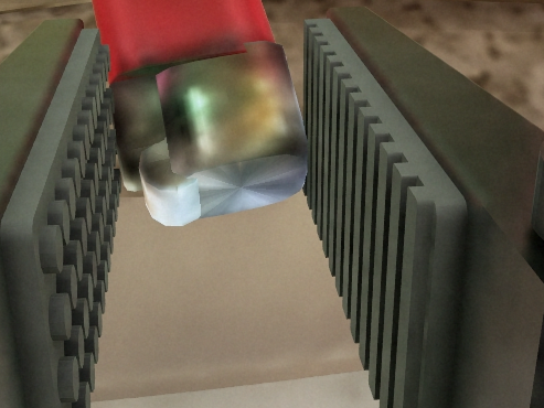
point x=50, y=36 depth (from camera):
9 centimetres.
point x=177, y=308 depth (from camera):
16 centimetres.
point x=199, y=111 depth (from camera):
10 centimetres.
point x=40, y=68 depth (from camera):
8 centimetres.
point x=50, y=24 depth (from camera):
10 centimetres.
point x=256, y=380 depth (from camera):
15 centimetres.
